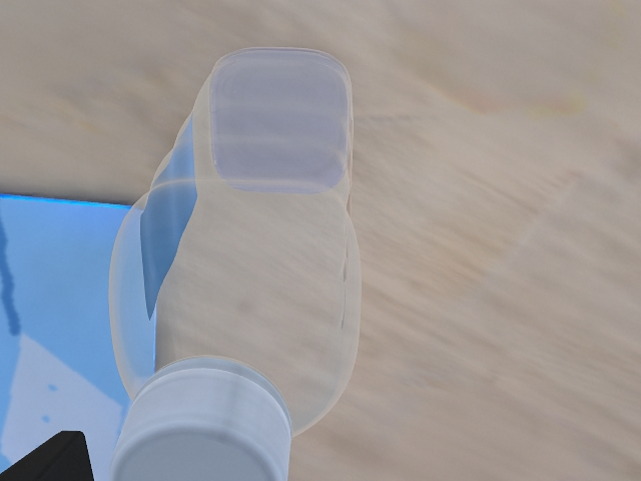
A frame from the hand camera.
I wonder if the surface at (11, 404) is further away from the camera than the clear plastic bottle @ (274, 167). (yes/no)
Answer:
yes
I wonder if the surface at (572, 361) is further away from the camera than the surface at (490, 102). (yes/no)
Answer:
yes
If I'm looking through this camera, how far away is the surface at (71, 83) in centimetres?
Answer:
around 34.2 centimeters
